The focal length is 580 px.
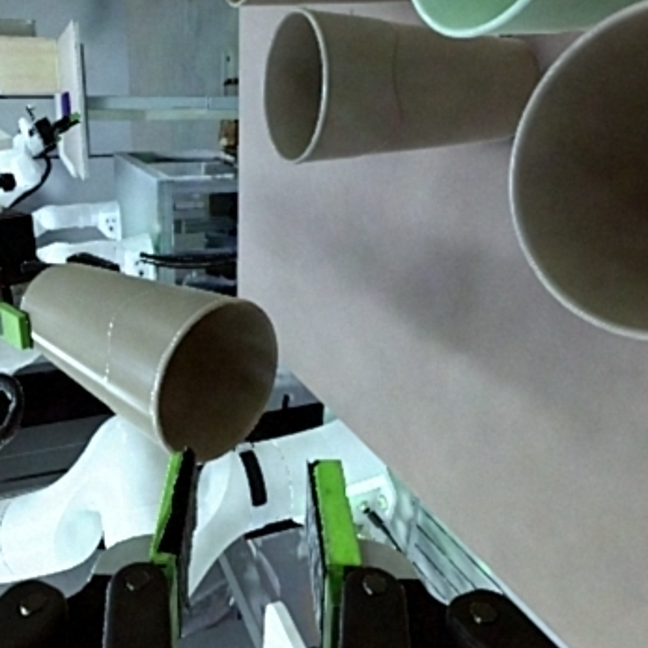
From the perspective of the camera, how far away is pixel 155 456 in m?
0.751

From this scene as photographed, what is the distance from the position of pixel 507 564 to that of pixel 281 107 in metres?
0.377

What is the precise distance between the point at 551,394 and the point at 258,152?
1.768ft

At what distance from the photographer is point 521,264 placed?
1.383ft

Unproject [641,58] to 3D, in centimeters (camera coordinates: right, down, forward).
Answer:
(9.4, -8.2, 18.8)

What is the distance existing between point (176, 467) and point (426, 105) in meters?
0.271

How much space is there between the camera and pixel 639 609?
38.8 centimetres

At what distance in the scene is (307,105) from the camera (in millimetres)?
387

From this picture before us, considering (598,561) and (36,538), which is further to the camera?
(36,538)

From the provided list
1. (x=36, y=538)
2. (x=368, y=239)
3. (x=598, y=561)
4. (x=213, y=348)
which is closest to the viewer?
(x=213, y=348)

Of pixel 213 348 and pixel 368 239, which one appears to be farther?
pixel 368 239

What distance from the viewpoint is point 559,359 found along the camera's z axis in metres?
0.408

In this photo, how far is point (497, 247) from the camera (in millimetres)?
438

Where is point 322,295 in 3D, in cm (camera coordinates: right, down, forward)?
(-0.8, -3.5, 68.9)

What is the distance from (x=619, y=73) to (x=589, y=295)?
0.230 ft

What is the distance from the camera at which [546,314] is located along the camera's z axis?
1.348ft

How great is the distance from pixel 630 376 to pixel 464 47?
21.3 cm

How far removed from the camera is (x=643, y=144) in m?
0.221

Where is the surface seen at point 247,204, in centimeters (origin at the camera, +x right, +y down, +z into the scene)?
(-12.2, -18.5, 86.7)

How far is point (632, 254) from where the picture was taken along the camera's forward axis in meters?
0.216

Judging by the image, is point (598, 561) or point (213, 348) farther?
point (598, 561)

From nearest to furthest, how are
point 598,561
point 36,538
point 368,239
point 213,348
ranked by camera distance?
point 213,348 < point 598,561 < point 368,239 < point 36,538

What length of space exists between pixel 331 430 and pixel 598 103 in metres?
0.726
